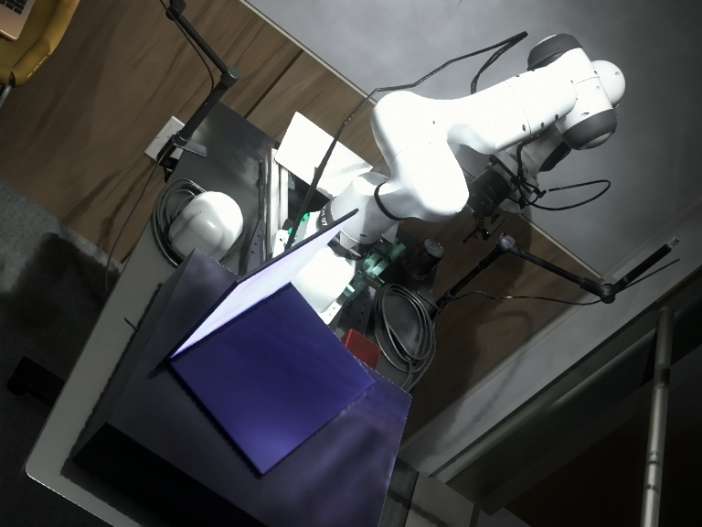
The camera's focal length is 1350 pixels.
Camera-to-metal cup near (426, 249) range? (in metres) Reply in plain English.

In camera coordinates, the metal cup near (426, 249) has a depth of 2.81 meters.

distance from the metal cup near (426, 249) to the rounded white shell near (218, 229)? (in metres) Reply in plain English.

Measured point to point, the metal cup near (426, 249) and the rounded white shell near (218, 229) are 0.58 meters apart.

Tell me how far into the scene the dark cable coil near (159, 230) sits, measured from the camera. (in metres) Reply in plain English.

The distance between the lens and the dark cable coil near (159, 230) is 2.47 meters.

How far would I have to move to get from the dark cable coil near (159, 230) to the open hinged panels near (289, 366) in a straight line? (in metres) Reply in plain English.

In the real scene, the dark cable coil near (159, 230) and the open hinged panels near (289, 366) are separated by 0.39 meters, point to point.

